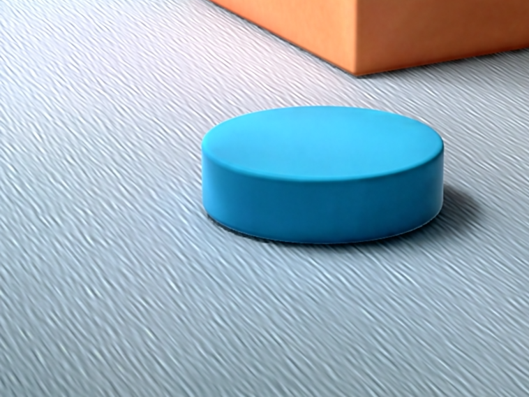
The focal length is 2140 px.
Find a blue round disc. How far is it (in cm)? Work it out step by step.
Pixel: (400, 187)
Endpoints: (201, 174), (443, 174)
Span in pixels = 443 − 201 = 242 px
Actual span ≈ 5.0 cm
Depth = focal length × actual span / span in pixels = 2140 × 5.0 / 242 = 44.2 cm
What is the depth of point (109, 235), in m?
0.434
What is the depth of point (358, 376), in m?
0.369
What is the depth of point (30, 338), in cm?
38.3
